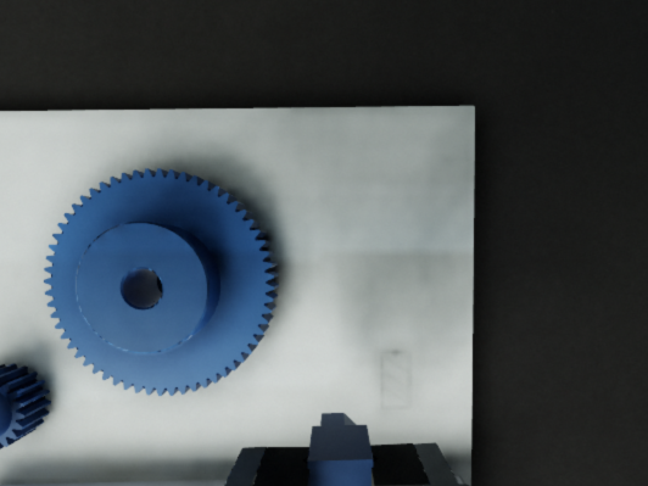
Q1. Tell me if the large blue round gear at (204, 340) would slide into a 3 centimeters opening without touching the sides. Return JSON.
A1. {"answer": false}

